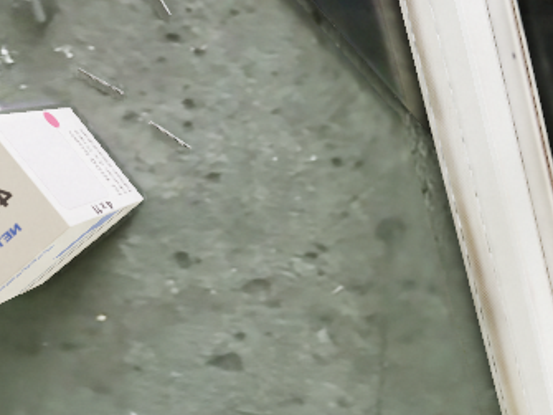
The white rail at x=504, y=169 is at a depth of 54.4 cm.
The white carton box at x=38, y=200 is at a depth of 55.2 cm.
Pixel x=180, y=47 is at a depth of 62.2 cm.
